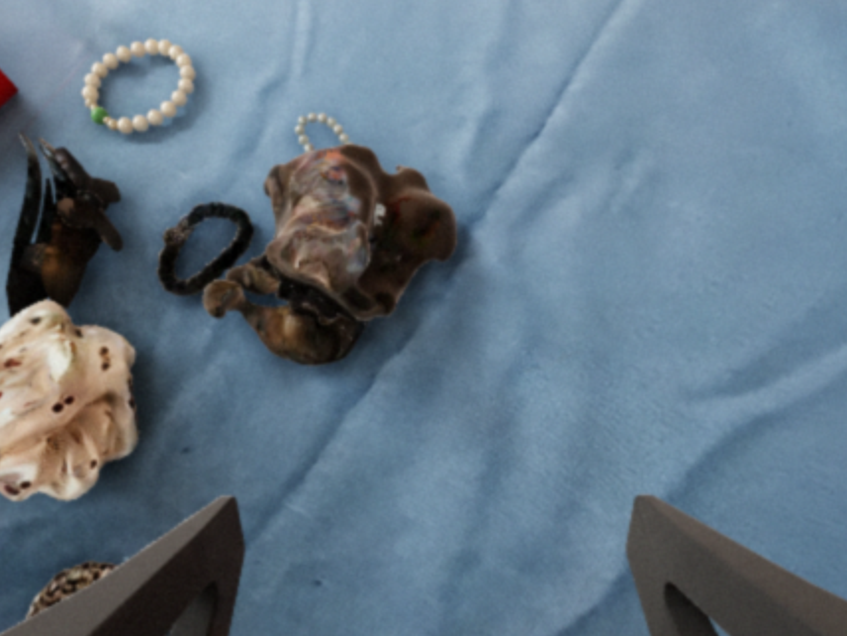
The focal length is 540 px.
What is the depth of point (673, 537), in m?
0.08
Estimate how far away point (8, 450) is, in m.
0.22
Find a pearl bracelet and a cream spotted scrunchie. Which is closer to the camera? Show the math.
Pearl bracelet: pixel (92, 86), depth ≈ 34.7 cm
Cream spotted scrunchie: pixel (38, 383), depth ≈ 22.4 cm
Depths: 22.4 < 34.7
Answer: cream spotted scrunchie
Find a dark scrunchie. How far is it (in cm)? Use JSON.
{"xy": [349, 238], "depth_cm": 22.0}
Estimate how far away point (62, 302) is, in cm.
28.6
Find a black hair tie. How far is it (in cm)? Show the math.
Location: (187, 226)
Edge pixels: (160, 281), (245, 210)
Apparent size = √((245 - 160)² + (281 - 210)²) = 111 px
True size ≈ 6.1 cm
Distance = focal length × true size / apparent size = 540 × 6.1 / 111 = 29.7 cm
